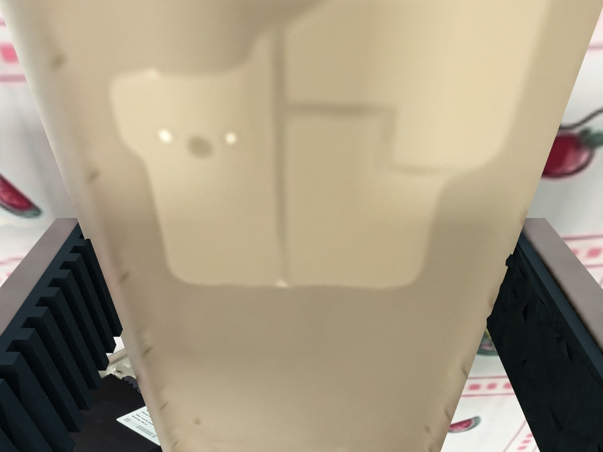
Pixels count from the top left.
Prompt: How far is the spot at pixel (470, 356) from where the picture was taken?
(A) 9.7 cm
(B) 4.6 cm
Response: (A)

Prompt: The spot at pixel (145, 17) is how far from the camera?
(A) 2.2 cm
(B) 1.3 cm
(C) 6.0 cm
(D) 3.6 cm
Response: (C)

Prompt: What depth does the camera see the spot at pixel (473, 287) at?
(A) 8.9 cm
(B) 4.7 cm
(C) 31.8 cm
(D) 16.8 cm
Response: (A)

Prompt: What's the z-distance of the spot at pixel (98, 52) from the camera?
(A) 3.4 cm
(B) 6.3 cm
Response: (B)

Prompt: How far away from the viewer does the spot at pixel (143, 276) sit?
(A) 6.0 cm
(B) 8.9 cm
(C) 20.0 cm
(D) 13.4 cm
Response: (B)

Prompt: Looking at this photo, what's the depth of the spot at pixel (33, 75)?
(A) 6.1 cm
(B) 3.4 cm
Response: (A)

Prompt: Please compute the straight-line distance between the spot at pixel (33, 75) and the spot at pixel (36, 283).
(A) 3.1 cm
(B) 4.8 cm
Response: (A)

